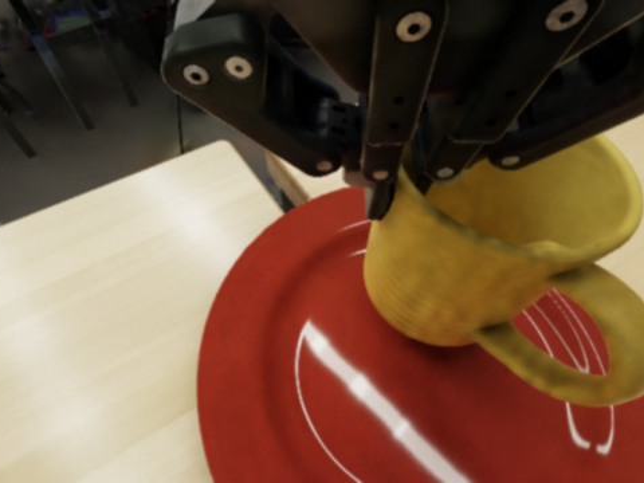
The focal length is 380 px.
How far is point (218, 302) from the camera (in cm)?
23.4
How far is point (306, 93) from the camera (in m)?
0.12
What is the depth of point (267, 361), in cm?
22.4
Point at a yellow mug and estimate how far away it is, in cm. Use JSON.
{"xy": [501, 264], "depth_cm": 12.3}
